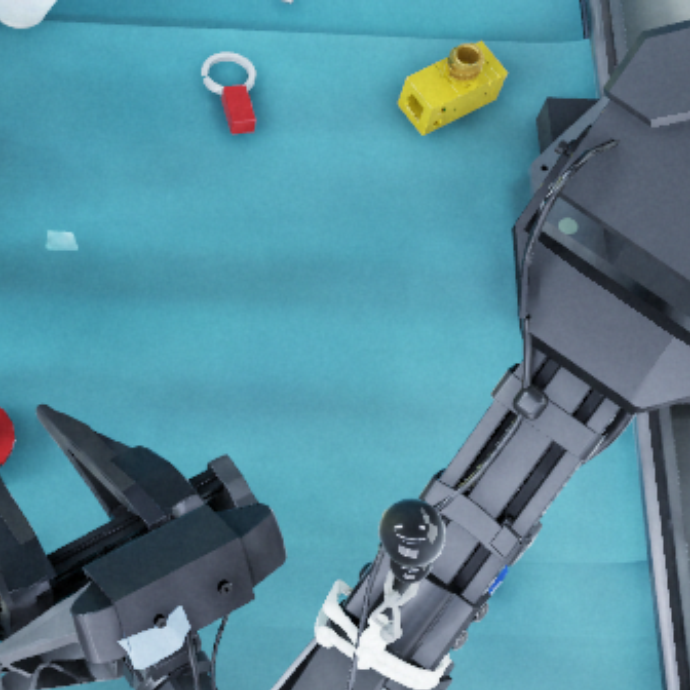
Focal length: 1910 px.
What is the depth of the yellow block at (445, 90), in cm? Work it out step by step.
Real size ≈ 6.1 cm
Edge pixels: (406, 115), (497, 59)
Apparent size = √((497 − 406)² + (115 − 59)²) = 107 px
Depth = focal length × real size ÷ apparent size = 1910 × 6.1 ÷ 107 = 108.9 cm
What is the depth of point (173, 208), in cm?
108.2
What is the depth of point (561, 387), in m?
0.717
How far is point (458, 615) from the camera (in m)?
0.747
